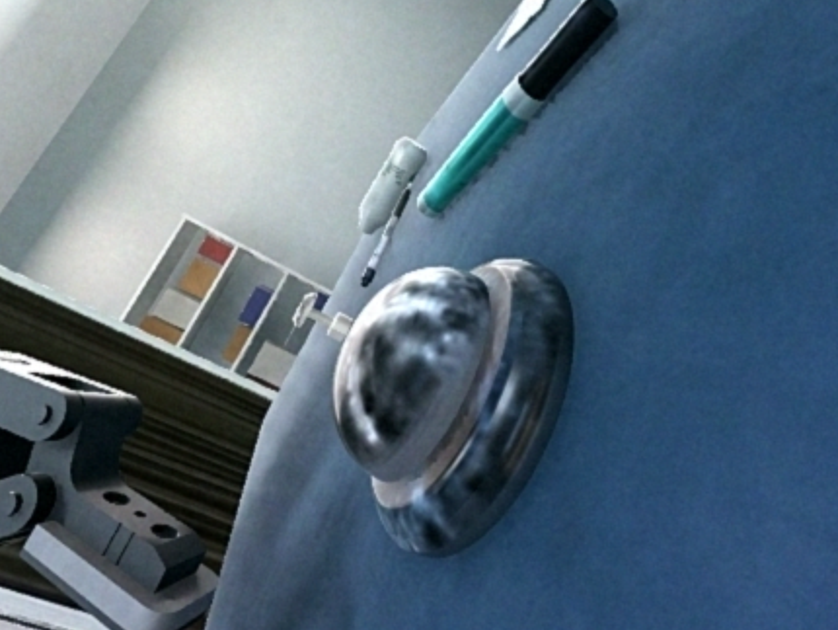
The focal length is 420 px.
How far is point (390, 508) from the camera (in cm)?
10.1
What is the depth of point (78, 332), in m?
0.932
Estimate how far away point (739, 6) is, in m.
0.095
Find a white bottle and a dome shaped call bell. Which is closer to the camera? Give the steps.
White bottle: at (398, 168), depth: about 46.7 cm
Dome shaped call bell: at (408, 393), depth: about 8.9 cm
Depths: 8.9 < 46.7
Closer to the camera: dome shaped call bell
